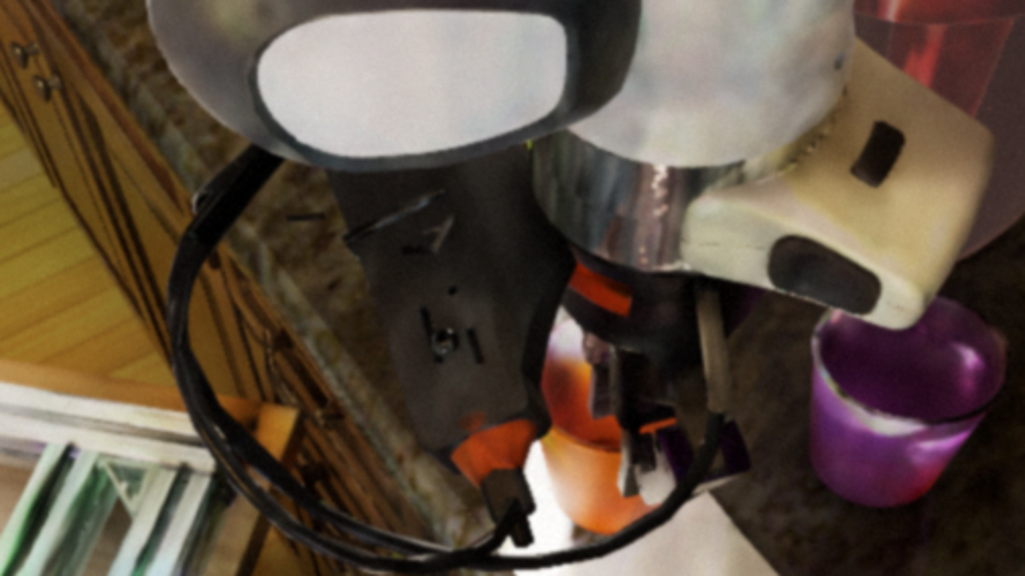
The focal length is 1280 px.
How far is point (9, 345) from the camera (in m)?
2.012
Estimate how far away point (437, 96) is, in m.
0.287
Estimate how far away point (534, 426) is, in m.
0.358
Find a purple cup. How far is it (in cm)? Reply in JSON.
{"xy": [906, 378], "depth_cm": 62.5}
